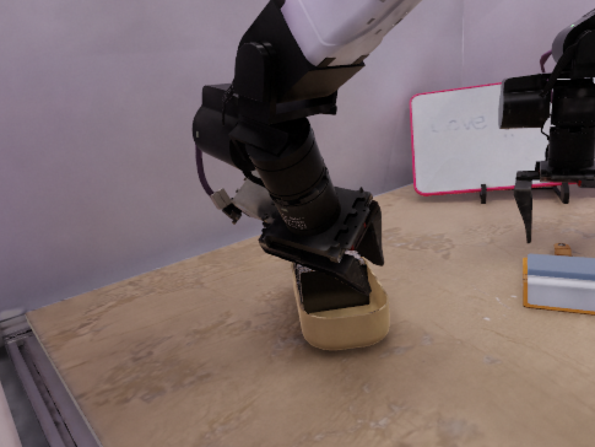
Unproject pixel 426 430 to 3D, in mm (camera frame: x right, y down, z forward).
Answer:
(108, 174, 392)

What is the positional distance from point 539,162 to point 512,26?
64.0 centimetres

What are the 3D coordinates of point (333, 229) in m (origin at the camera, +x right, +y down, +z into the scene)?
(0.034, 0.005, 0.445)

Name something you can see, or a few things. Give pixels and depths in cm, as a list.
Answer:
- beige oval container (362, 322): 49.8 cm

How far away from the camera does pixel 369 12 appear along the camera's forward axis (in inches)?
11.50

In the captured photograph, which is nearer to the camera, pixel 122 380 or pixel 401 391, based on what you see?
pixel 401 391

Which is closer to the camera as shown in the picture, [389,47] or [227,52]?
[227,52]

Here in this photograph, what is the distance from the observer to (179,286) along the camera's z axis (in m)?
0.716

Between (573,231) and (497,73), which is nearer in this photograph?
(573,231)

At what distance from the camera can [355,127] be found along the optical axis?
1085mm

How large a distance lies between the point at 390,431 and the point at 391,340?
14.1 cm

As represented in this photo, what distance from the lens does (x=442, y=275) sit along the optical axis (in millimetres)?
672

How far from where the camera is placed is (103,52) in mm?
725

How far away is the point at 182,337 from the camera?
57.4 cm

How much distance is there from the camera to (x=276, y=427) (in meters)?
0.411

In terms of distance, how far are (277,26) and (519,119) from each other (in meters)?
0.439

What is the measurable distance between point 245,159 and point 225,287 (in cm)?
32.3

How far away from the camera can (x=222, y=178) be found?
89.2 centimetres
